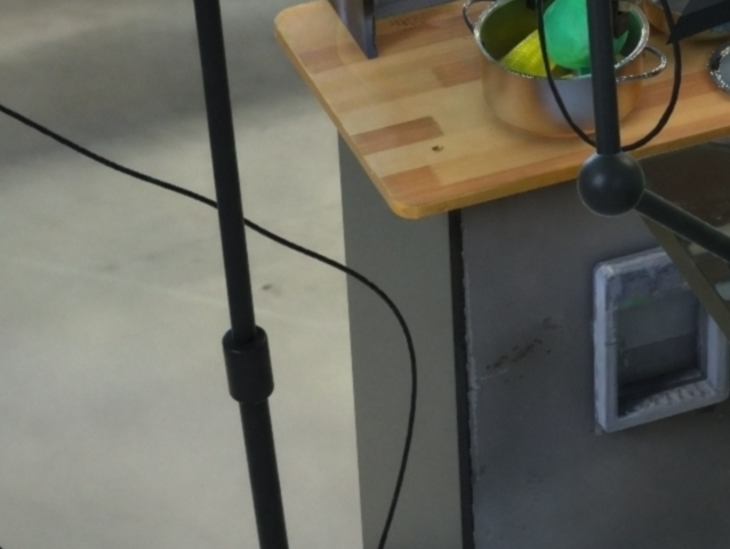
Relative to the camera, pixel <167, 47> is deeper than pixel <676, 447> by 0.97 m.
Looking through the camera, pixel <345, 174> is about 3.41 m away.
The distance between the lens and pixel <393, 295> is 3.36 m.
Of pixel <326, 221> and pixel <578, 33>, nearest the camera position is pixel <578, 33>.
